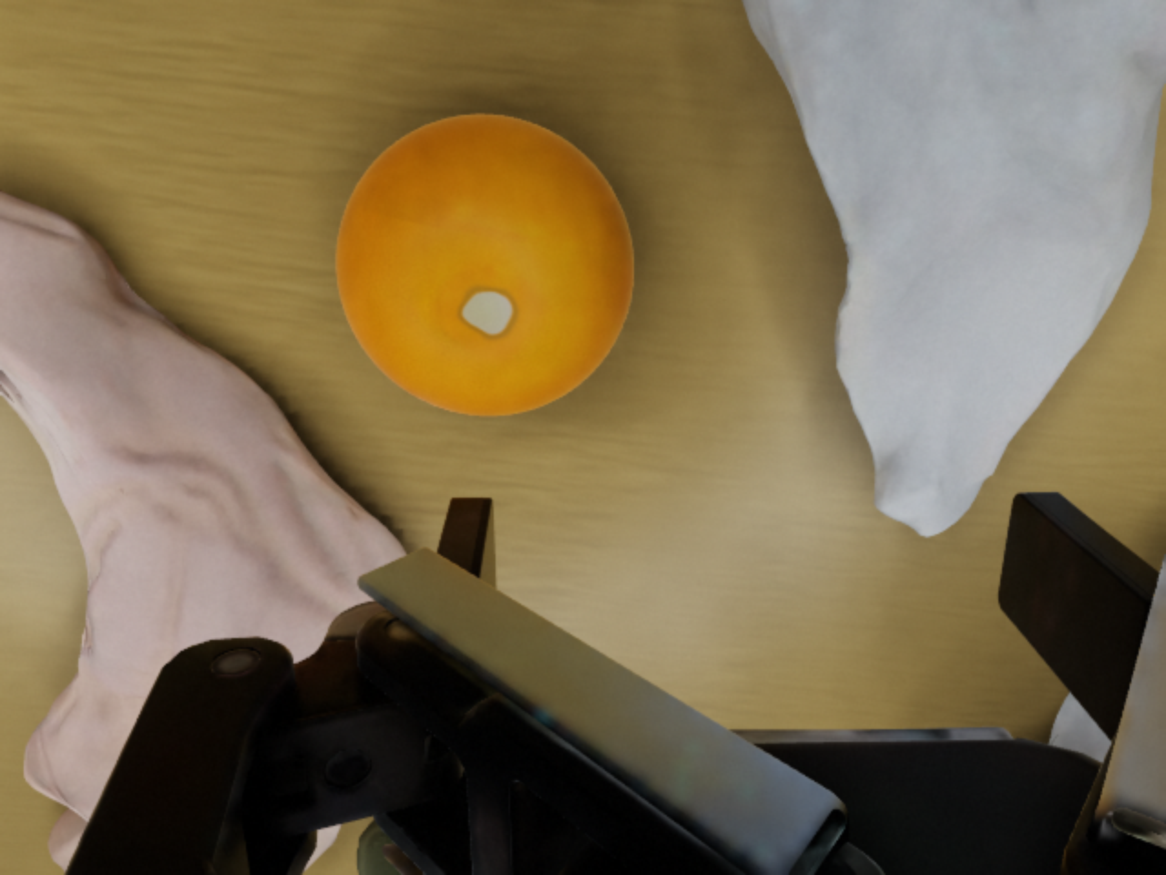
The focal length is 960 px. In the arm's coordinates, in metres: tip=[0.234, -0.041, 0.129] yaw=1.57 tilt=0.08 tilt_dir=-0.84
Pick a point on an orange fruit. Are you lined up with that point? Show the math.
Orange fruit: at (507, 206)
Where the gripper would land: (691, 327)
Gap right in the picture ≈ -0.046 m
Gap up in the picture ≈ 0.044 m
Picture right, in the arm's axes = (cos(yaw), sin(yaw)) = (cos(1.57), sin(1.57)) = (0.001, 1.000)
Picture up, in the arm's axes = (-sin(yaw), cos(yaw)) = (-1.000, 0.001)
Move = gap right · picture right + gap up · picture up = -0.046 · (0.001, 1.000) + 0.044 · (-1.000, 0.001) = (-0.044, -0.046) m
Goal = tip + move = (0.234, -0.041) + (-0.044, -0.046) = (0.190, -0.087) m
Length of the move = √((-0.044)² + (-0.046)²) = 0.064 m
Lined up (within 0.02 m)? 0.064 ≥ 0.02, so no
